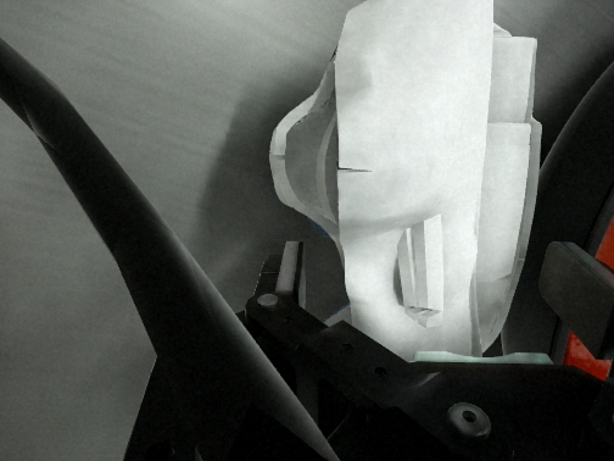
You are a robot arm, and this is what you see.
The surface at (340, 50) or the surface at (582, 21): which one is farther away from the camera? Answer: The surface at (582, 21)
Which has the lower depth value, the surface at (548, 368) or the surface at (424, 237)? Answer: The surface at (548, 368)
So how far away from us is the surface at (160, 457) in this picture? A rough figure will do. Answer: 7 centimetres
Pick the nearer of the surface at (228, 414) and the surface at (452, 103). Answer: The surface at (228, 414)
